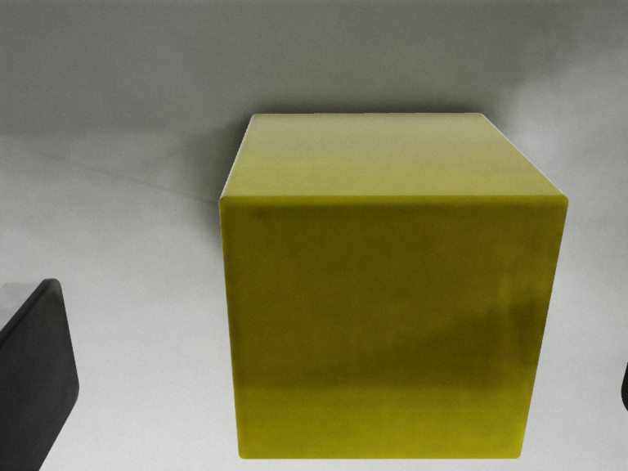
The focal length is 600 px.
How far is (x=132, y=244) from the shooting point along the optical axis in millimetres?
141

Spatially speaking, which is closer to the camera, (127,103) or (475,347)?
(475,347)

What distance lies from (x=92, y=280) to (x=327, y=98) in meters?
0.072

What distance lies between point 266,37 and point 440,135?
41 mm

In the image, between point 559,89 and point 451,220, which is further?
point 559,89

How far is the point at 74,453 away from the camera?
6.68 inches

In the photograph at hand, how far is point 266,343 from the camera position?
9.4cm

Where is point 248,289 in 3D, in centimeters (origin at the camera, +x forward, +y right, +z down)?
(9.0, -1.0, 0.8)

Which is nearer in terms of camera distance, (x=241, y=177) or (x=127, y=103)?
(x=241, y=177)

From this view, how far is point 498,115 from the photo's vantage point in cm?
12.8

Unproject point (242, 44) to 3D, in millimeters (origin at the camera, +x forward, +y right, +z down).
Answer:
(122, -15, -39)

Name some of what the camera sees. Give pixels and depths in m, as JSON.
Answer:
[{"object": "yellow block", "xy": [361, 230], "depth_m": 0.085}]

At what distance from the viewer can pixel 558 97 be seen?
12.6 cm

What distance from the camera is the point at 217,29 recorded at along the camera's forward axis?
0.396 ft

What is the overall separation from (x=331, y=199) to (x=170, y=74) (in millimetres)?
59

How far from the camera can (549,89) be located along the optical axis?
126mm

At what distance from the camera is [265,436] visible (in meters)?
0.102

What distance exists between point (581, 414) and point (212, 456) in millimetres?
103
